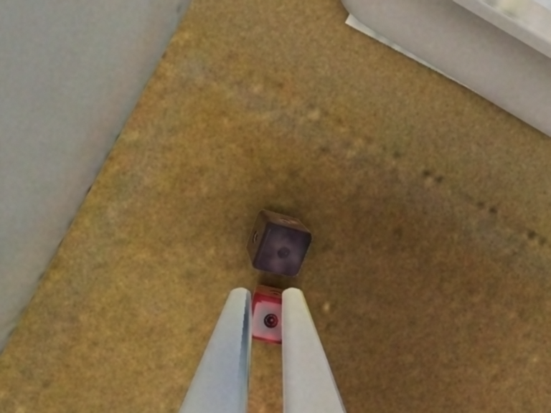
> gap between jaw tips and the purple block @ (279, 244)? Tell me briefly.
12.3 cm in a straight line.
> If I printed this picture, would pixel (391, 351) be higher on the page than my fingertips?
No.
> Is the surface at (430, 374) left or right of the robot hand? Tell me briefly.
I'm going with right.
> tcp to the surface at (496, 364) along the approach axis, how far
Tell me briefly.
8.5 cm.
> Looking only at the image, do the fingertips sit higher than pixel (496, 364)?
Yes.
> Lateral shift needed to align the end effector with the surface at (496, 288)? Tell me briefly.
My estimate is 18.8 cm to the right.
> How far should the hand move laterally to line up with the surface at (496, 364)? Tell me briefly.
From here, 18.8 cm to the right.
